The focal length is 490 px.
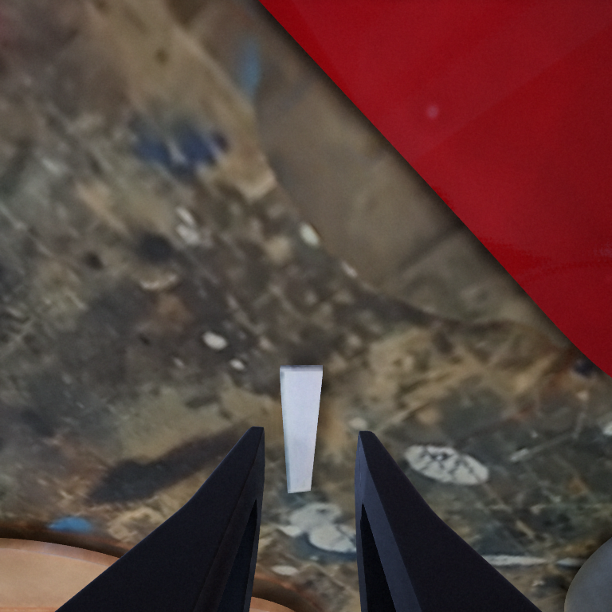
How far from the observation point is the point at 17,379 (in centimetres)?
11.2

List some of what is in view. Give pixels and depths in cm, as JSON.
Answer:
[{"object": "small white offcut", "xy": [300, 428], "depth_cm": 11.2}]

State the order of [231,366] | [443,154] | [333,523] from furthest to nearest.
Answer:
1. [333,523]
2. [231,366]
3. [443,154]

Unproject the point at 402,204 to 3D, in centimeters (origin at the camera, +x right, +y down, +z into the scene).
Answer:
(1.8, -1.9, 9.0)

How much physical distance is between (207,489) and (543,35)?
8.7cm

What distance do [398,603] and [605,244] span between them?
0.07 metres

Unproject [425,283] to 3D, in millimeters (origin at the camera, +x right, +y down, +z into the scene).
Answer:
(24, -5, 98)

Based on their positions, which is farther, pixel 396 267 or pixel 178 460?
pixel 178 460

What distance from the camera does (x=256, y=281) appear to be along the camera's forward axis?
0.10m

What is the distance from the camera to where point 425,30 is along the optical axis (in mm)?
74

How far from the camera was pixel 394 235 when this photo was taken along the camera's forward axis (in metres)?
0.09

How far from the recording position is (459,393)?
0.11 meters

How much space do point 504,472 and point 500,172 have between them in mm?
77

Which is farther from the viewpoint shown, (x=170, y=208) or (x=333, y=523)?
(x=333, y=523)

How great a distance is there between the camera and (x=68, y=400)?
114 millimetres

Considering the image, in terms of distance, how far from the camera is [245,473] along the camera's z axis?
0.08 metres

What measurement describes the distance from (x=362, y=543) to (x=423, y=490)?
0.04 meters

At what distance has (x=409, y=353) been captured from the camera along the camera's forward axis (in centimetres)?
10.5
